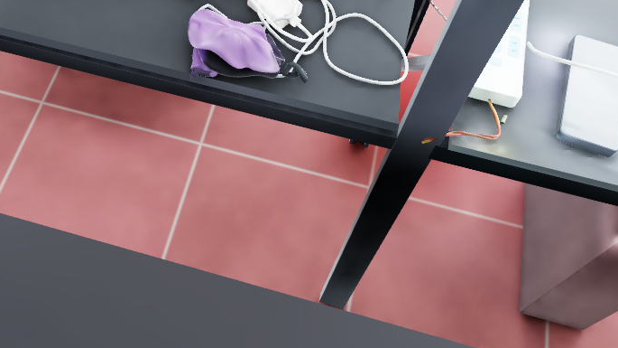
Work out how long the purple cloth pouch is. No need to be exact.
4 inches
